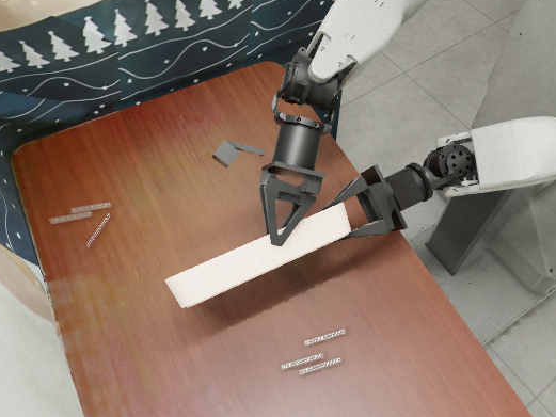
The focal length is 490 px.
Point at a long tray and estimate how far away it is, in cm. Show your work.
Location: (329, 230)
Opposite edges: (174, 294), (347, 218)
Size in the image = sqrt((347 - 174)**2 + (294 - 218)**2) = 189 px
True size ~ 24.5 cm
Depth = focal length * true size / size in the image = 490 * 24.5 / 189 = 63.5 cm
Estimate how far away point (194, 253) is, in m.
0.883
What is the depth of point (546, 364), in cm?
153.6
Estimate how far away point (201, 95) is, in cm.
108.4
